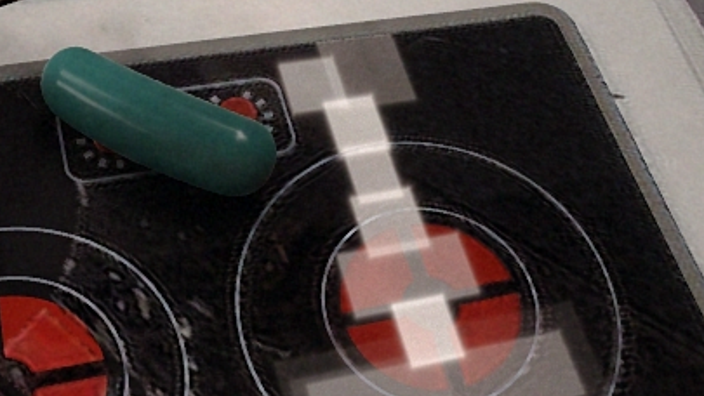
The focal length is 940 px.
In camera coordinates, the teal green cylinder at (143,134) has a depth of 10in.
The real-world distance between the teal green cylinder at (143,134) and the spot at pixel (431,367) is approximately 4in.
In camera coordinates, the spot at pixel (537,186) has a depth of 11in.
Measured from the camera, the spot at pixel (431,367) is 10in away.
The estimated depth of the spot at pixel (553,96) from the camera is 12in.
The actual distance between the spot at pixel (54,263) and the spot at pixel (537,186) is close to 6in.
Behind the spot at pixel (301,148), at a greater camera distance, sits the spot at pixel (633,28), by 2in.
